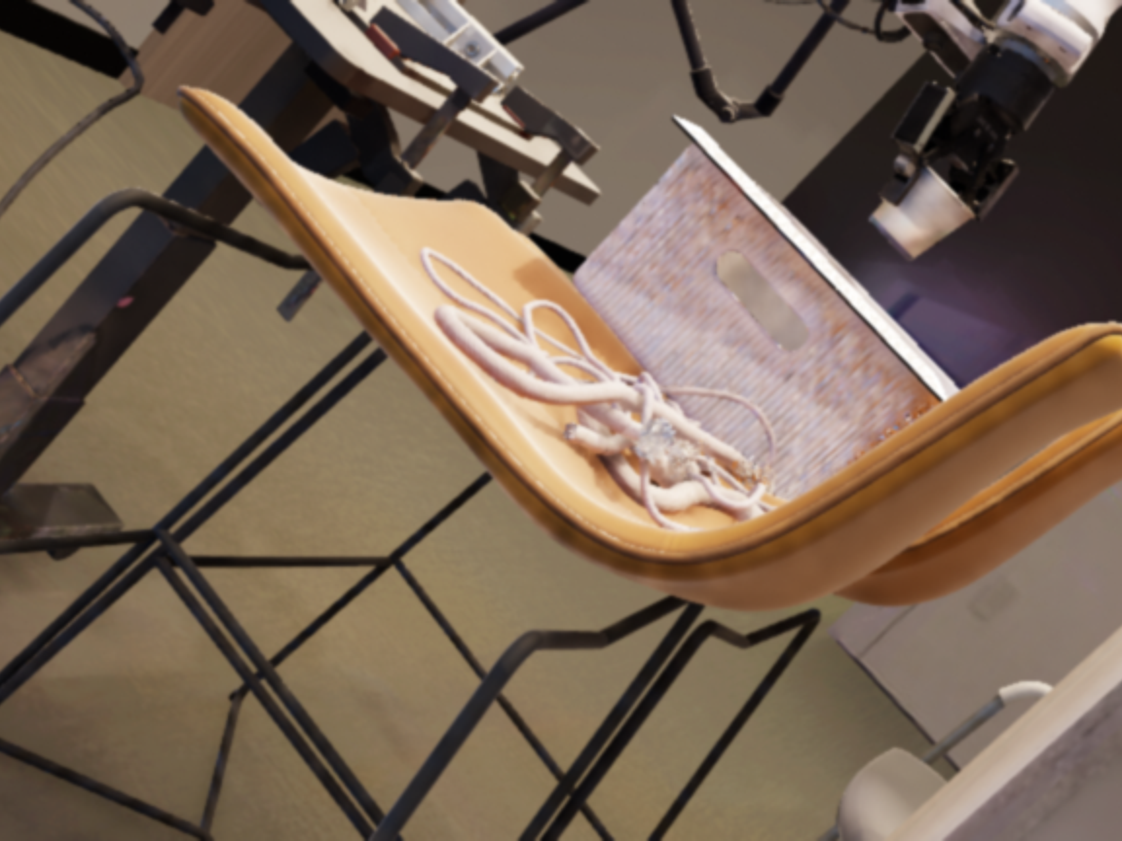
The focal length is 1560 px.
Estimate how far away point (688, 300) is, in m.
1.270
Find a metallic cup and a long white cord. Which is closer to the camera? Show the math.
Metallic cup: at (914, 232), depth ≈ 137.4 cm
Long white cord: at (591, 359), depth ≈ 116.2 cm
Compare the depths: 116.2 < 137.4
Closer to the camera: long white cord
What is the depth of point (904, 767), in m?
2.142
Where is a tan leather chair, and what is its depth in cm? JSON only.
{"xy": [928, 456], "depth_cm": 78.3}
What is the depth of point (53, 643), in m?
1.461
